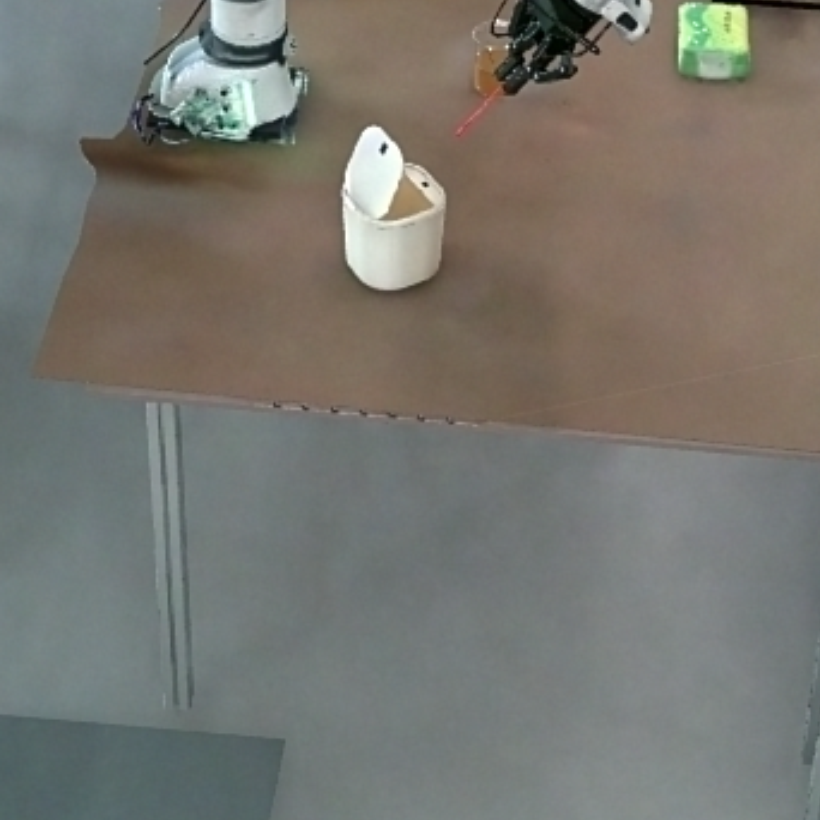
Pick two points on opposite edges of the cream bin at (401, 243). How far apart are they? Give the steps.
Real size: about 14.4 cm
Opposite edges: (343, 208), (445, 208)
Size in pixels = 445 - 343 = 102 px
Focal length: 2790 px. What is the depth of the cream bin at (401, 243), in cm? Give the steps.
Distance = focal length * real size / size in pixels = 2790 * 14.4 / 102 = 393.9 cm
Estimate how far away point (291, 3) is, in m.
4.527
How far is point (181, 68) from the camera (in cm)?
422.1
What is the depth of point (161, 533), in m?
4.079
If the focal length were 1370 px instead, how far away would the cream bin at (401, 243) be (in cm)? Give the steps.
Distance = focal length * real size / size in pixels = 1370 * 14.4 / 102 = 193.4 cm
